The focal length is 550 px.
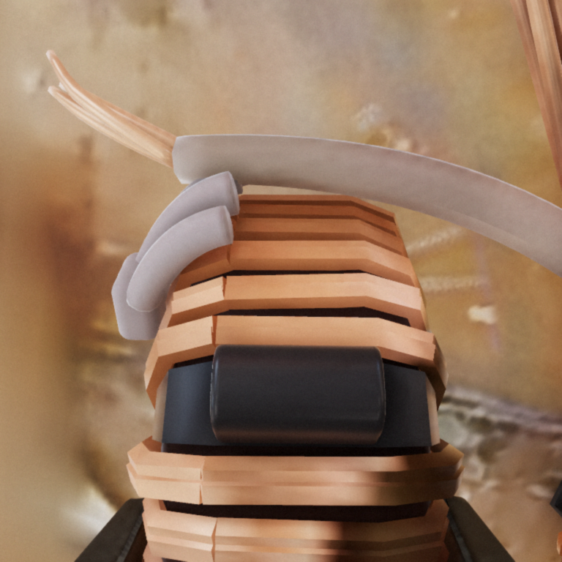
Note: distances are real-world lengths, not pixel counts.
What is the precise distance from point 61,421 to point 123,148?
13.7 centimetres

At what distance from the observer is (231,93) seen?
21.5 centimetres

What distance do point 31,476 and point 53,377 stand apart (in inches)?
2.31

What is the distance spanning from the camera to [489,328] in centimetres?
22.4

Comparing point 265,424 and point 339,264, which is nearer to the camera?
point 265,424

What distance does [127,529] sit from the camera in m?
0.08

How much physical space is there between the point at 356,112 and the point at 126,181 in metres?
0.10

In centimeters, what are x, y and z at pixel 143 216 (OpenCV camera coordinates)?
(-5.9, -2.8, 23.4)

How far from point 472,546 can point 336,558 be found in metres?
0.02

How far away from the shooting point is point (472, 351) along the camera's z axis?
0.23 m

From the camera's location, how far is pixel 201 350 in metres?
0.07

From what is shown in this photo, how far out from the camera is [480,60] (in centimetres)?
19.9

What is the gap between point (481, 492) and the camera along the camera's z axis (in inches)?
9.59

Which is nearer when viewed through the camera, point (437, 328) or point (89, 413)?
point (437, 328)

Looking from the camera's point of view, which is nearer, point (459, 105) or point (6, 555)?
point (459, 105)

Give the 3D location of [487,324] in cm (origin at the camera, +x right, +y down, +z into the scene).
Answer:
(8.4, 1.8, 22.4)

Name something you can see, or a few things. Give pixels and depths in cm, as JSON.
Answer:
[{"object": "toroid", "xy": [261, 328], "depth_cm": 7.5}]

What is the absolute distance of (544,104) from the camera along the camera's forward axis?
8.6cm
